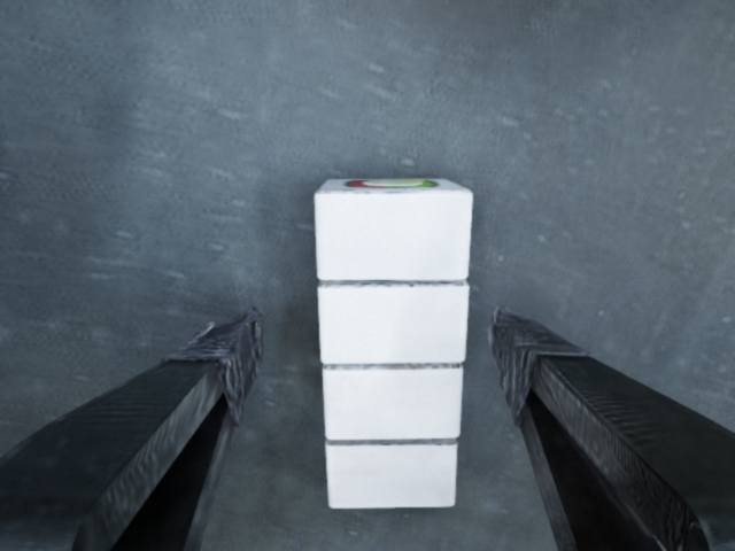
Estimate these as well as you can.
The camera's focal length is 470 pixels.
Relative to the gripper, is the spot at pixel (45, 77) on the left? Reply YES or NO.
YES
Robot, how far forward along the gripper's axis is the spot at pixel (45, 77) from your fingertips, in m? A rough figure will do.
0.04
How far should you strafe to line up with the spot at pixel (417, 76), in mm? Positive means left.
-12
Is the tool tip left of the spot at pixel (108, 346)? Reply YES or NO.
NO
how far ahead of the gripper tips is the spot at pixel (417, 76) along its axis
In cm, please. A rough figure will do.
4
